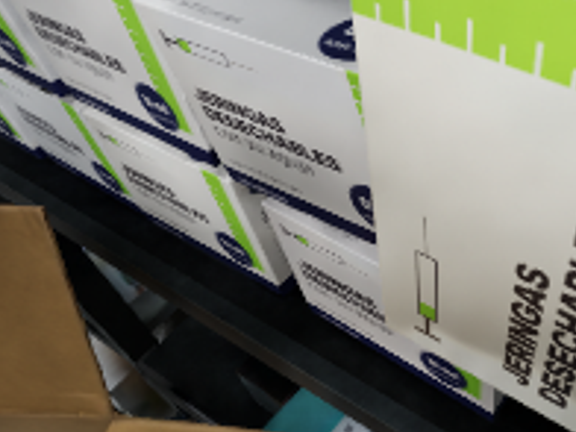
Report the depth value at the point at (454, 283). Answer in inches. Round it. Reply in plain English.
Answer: The point at (454, 283) is at a depth of 9 inches.
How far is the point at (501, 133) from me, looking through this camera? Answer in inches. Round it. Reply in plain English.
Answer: Along the camera's viewing axis, the point at (501, 133) is 6 inches out.
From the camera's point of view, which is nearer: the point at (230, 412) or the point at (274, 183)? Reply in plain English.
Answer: Out of the point at (230, 412) and the point at (274, 183), closest to the camera is the point at (274, 183).
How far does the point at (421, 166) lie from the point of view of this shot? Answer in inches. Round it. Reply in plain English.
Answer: The camera's distance to the point at (421, 166) comes out to 8 inches.
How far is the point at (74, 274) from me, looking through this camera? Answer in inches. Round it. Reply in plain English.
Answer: Along the camera's viewing axis, the point at (74, 274) is 45 inches out.
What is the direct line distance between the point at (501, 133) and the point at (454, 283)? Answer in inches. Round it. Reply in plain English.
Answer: The distance separating the point at (501, 133) and the point at (454, 283) is roughly 3 inches.
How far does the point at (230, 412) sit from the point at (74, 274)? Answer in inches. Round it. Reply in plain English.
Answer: From the point at (74, 274) to the point at (230, 412) it is 15 inches.
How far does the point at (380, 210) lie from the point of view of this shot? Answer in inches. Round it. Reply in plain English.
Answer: As far as I can tell, the point at (380, 210) is 9 inches from the camera.
